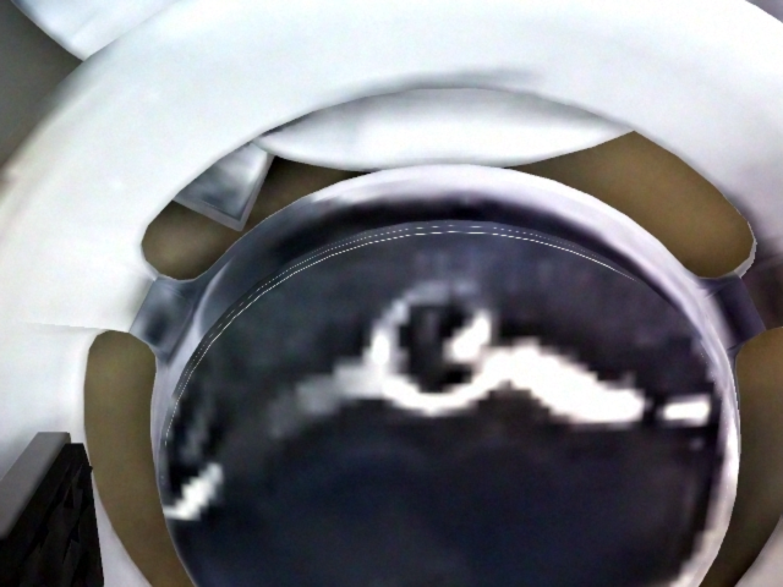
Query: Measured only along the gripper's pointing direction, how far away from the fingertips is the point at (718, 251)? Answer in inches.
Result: Counting only the direction the gripper points, the point at (718, 251) is ahead of the jaw tips by 1.1 inches.
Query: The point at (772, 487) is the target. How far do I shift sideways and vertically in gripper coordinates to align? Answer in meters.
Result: To center the point at (772, 487) on the tool axis, the gripper moves 0.052 meters to the right and 0.011 meters down.
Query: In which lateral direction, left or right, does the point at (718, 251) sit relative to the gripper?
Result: To center on the point at (718, 251), the arm must translate right.
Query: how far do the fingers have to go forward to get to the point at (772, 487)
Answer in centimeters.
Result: The forward offset of the point at (772, 487) from the gripper's fingertips along the gripper's axis is 2.2 centimeters.
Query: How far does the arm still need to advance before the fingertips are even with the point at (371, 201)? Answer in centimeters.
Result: For the fingertips to be even with the point at (371, 201), the arm must advance 0.8 centimeters.
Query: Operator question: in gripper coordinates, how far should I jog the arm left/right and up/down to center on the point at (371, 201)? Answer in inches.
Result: To center the point at (371, 201) on the tool axis, the gripper moves 0.4 inches to the left and 1.6 inches up.
